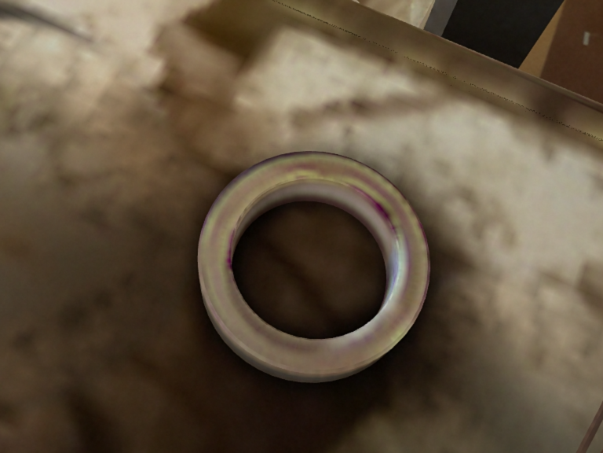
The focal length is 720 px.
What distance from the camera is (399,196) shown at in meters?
0.159

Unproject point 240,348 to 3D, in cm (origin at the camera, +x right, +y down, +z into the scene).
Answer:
(-1.2, 2.5, 14.7)

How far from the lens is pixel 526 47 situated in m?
0.336

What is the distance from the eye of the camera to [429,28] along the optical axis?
0.381 m

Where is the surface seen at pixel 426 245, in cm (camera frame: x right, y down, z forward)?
(2.7, 0.4, 15.6)

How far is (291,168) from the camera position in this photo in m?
0.159

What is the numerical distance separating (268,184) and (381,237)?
2.9 cm

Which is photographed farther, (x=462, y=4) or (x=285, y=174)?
(x=462, y=4)

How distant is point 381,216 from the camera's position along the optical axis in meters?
0.158

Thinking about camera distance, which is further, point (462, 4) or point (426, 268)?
point (462, 4)

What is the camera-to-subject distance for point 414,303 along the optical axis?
0.494 feet

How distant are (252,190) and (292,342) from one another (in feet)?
0.112

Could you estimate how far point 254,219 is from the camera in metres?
0.167

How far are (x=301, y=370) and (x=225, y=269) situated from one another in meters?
0.026

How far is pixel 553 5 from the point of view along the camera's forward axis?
30.8 cm
